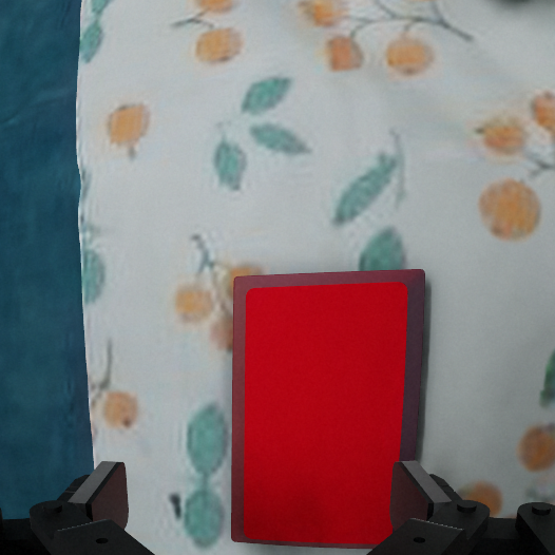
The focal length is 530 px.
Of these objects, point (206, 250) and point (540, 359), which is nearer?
point (540, 359)

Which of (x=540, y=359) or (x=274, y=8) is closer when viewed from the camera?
(x=540, y=359)

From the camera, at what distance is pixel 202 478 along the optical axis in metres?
0.25

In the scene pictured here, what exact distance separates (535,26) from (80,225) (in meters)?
0.25

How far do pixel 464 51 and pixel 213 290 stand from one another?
0.17 metres

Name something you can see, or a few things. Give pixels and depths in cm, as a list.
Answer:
- red rectangular box (306, 485): 22.5 cm

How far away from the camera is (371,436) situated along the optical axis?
8.63 inches

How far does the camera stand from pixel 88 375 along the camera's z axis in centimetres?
26.4

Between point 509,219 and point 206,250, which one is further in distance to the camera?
point 206,250

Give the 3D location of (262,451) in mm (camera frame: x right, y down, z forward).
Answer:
(-7, 77, 229)

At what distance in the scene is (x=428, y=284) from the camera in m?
0.23

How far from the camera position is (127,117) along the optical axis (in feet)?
0.85

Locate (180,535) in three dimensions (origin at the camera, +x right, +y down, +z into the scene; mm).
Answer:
(-50, 135, 253)

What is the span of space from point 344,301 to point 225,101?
113 millimetres

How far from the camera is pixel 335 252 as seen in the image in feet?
0.78

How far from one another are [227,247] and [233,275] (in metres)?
0.01

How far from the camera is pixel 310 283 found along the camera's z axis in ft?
0.74

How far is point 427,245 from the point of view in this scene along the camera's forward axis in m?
0.23
